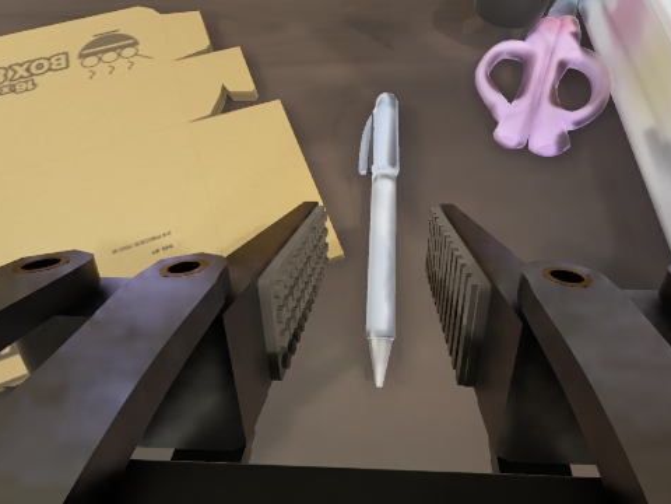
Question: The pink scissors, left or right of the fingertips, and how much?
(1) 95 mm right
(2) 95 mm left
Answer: (1)

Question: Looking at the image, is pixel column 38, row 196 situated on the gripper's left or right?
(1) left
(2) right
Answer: (1)

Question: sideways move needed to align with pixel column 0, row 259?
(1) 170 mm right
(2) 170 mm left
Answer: (2)

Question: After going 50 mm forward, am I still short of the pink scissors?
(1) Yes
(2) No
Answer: (1)

